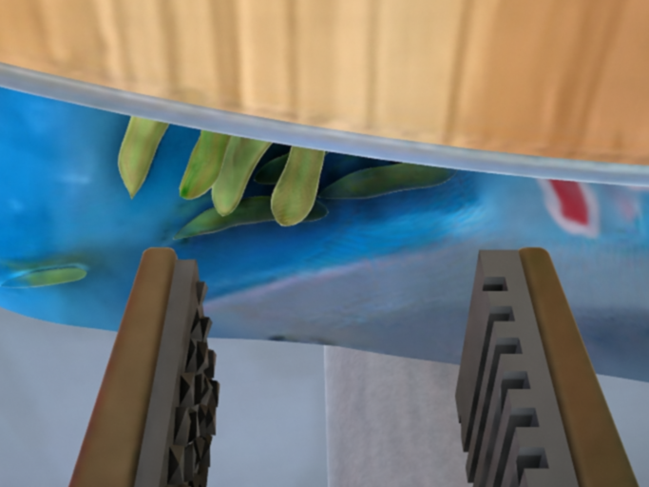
What's the depth of the bean pod @ (202,165) in this frame? Answer: About 25.4 cm from the camera.
Depth to the bean pods @ (396,176), please. Answer: Approximately 28.2 cm.
So how far away from us is the surface at (334,181) in this picture? Answer: Somewhere near 28.9 cm.
Is the surface at (33,272) nearer to the camera than the surface at (275,443), or the other way round? Answer: That's the surface at (33,272).
Is the surface at (91,226) less than 12 cm away from where the picture was taken? Answer yes or no. Answer: no
